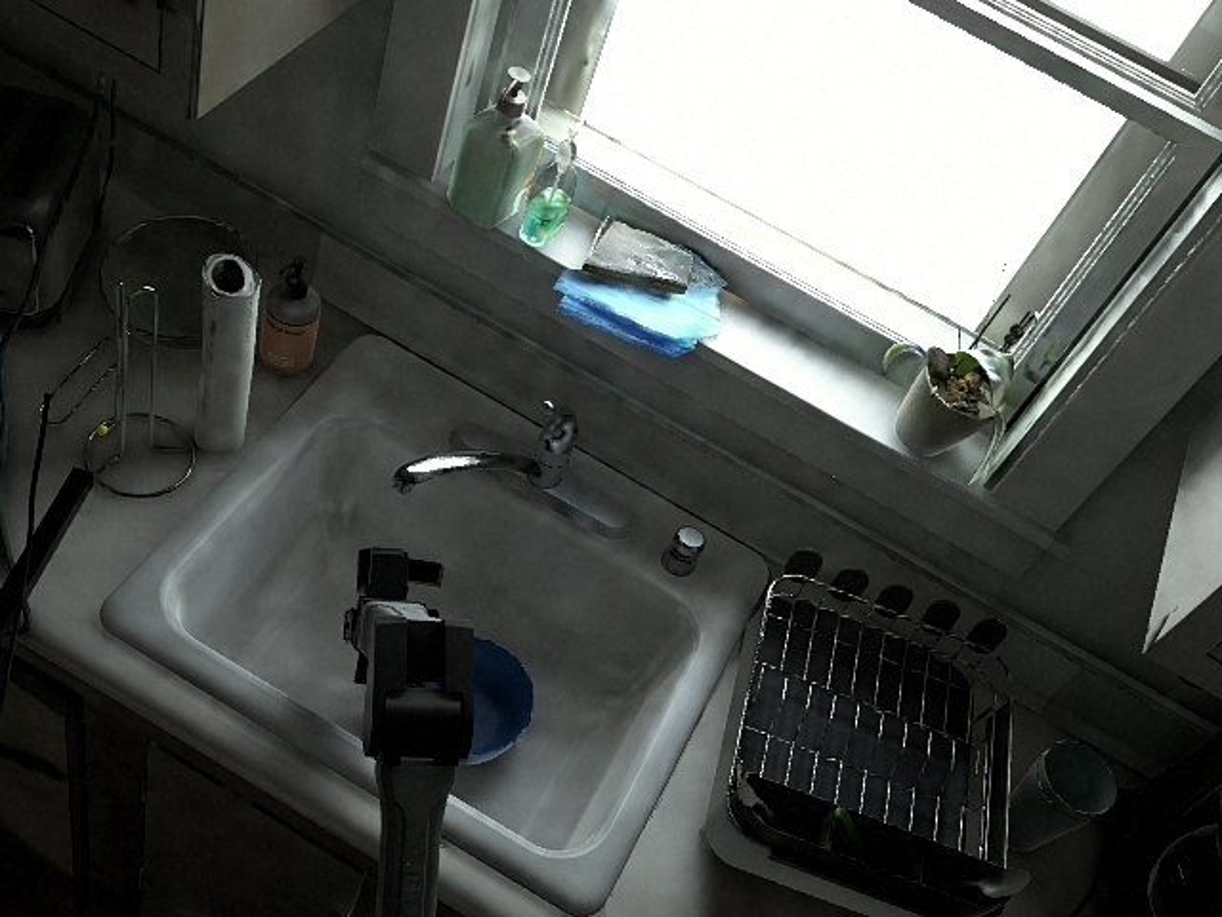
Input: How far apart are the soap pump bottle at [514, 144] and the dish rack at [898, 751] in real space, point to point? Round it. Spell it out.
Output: three feet
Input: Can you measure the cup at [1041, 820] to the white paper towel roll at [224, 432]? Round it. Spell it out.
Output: three feet
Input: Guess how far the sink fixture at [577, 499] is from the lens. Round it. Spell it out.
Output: six feet
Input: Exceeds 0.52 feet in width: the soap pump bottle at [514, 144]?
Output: no
